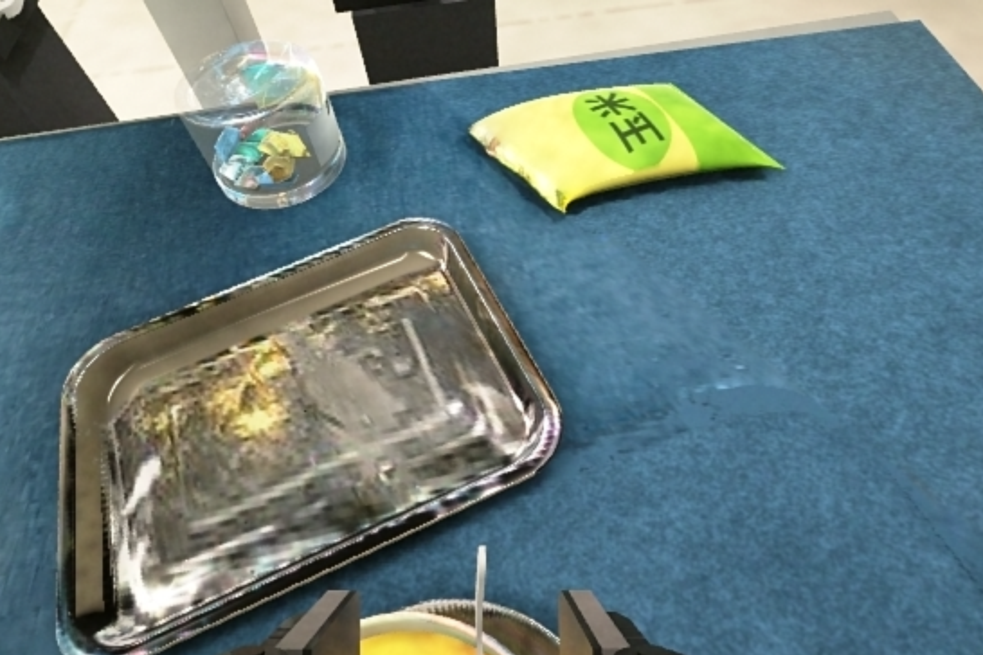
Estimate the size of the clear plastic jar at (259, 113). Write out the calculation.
Actual size ≈ 11.2 cm
Opposite edges: (225, 46), (297, 188)
Size in pixels = √((297 − 225)² + (188 − 46)²) = 159 px
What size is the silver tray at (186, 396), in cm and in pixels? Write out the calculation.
Actual size ≈ 25.8 cm
Opposite edges: (57, 530), (509, 318)
Size in pixels = √((509 − 57)² + (530 − 318)²) = 499 px
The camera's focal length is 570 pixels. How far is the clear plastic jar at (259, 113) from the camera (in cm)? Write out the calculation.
Distance from the camera = focal length × actual size / size in pixels = 570 × 11.2 / 159 = 40.2 cm
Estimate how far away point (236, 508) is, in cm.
30.3
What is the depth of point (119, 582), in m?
0.288
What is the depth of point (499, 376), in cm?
33.0
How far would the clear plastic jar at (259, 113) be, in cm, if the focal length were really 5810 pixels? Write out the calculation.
Distance from the camera = focal length × actual size / size in pixels = 5810 × 11.2 / 159 = 409.3 cm
